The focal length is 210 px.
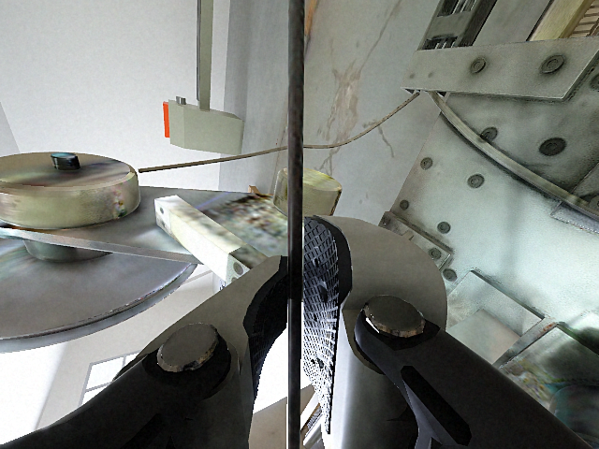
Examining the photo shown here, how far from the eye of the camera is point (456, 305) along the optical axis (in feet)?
0.776

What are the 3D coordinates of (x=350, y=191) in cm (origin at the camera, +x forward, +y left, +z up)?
(145.0, -35.6, 23.2)

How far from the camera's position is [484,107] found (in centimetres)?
21.7

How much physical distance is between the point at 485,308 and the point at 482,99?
217mm

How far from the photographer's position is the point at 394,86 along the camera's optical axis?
44.69 inches

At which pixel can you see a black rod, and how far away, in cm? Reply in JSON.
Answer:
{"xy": [294, 292], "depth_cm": 8.0}

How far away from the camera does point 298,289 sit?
8.1cm

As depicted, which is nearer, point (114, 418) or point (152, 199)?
point (114, 418)

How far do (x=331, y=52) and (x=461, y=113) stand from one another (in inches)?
69.94

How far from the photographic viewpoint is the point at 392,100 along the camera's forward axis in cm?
114.8

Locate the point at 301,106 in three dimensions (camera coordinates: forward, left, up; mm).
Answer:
(75, -1, 43)

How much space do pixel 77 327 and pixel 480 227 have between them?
394 mm

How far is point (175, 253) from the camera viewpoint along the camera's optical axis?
0.638ft

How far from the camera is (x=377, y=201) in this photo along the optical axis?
1257 mm

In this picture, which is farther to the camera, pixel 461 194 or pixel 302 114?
pixel 461 194

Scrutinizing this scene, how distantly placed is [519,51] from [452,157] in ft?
0.320

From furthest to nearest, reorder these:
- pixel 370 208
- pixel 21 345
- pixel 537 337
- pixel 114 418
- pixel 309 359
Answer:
pixel 370 208, pixel 537 337, pixel 21 345, pixel 309 359, pixel 114 418

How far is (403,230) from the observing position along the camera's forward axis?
28.6cm
